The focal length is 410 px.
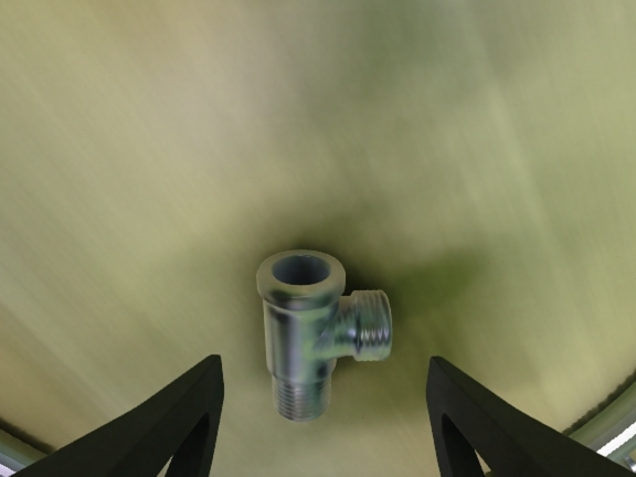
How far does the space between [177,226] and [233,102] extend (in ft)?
0.143

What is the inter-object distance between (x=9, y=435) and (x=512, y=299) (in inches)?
7.87

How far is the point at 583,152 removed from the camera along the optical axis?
119 millimetres

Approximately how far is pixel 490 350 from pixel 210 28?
13.9cm

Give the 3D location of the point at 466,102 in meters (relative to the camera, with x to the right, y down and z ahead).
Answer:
(0.042, -0.038, 0.114)

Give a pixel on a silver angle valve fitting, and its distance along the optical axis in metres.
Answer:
(315, 309), 0.113 metres

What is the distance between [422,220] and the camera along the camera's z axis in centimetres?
12.8

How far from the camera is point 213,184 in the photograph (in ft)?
0.411

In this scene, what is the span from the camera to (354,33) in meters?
0.108

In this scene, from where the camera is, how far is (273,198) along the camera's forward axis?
0.126 meters

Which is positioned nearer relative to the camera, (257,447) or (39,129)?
(39,129)

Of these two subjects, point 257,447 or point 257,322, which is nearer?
point 257,322

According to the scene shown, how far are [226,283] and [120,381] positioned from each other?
62 mm

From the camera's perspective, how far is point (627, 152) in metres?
0.119

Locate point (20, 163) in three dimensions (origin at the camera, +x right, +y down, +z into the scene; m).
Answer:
(-0.089, -0.022, 0.124)

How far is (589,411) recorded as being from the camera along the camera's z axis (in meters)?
0.158

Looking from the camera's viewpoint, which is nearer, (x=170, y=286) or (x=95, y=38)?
(x=95, y=38)

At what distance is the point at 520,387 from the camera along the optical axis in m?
0.154
